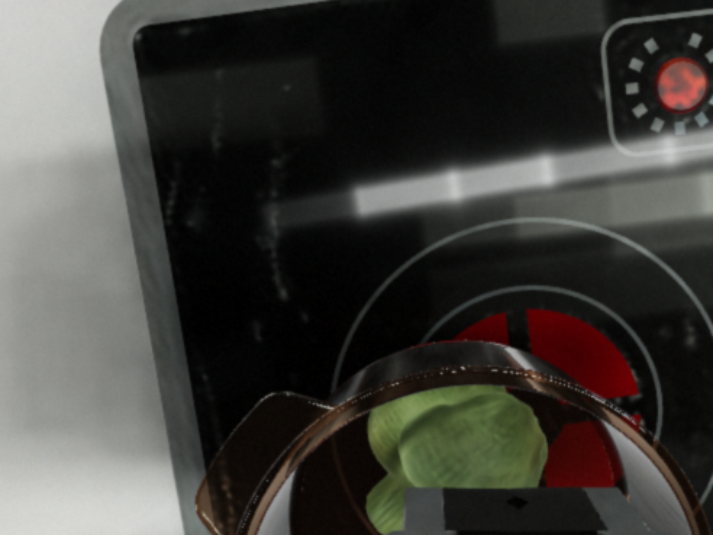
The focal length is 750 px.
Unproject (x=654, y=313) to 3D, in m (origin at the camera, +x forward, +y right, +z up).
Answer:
(0.162, 0.067, -0.010)

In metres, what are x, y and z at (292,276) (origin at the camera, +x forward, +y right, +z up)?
(0.166, -0.014, -0.002)

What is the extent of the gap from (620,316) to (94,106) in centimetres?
12.4

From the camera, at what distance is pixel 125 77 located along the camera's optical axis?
161 mm

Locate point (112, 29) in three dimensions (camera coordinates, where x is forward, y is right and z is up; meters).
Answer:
(0.160, -0.050, 0.049)

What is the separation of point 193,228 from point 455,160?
0.058 m

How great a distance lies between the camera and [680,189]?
157 mm

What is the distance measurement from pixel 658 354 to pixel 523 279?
35 millimetres

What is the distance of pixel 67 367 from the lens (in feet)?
0.578

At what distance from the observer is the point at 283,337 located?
0.168m

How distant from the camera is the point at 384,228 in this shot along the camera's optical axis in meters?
0.163

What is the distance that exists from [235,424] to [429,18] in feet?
0.322

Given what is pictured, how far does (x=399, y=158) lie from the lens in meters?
0.160

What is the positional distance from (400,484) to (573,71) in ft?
0.307

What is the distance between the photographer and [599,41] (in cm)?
15.4

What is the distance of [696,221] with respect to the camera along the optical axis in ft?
0.519

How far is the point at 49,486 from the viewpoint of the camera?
181 mm
